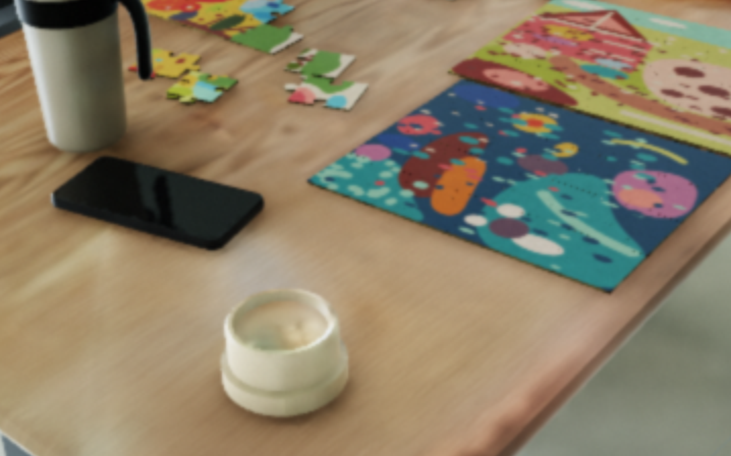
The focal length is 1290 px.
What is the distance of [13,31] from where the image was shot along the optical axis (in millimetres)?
1426

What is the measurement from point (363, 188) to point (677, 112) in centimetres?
30.5

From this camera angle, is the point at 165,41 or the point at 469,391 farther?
the point at 165,41

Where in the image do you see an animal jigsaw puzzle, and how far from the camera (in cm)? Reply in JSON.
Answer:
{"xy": [196, 3], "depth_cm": 143.0}

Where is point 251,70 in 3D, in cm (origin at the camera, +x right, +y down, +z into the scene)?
(-11.4, -15.8, 128.9)

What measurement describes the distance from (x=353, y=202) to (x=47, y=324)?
276 millimetres

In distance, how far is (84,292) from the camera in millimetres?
974

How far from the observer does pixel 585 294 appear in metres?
0.958

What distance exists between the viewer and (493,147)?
1136 millimetres

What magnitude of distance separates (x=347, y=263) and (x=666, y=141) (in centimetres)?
32.5

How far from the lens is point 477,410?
853mm

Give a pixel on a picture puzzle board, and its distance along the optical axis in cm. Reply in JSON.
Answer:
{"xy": [487, 149], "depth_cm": 113.4}

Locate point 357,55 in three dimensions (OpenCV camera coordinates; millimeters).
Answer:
(-8, -175, 1309)

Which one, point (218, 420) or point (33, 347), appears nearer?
point (218, 420)

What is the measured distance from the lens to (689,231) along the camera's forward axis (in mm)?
1024

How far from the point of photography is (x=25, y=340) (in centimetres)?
92.5

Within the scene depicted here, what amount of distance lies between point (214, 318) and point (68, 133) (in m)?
0.292

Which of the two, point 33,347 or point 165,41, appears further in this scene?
point 165,41

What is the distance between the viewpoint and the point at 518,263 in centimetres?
99.2

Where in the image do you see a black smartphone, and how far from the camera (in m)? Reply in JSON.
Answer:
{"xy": [125, 190], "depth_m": 1.077}
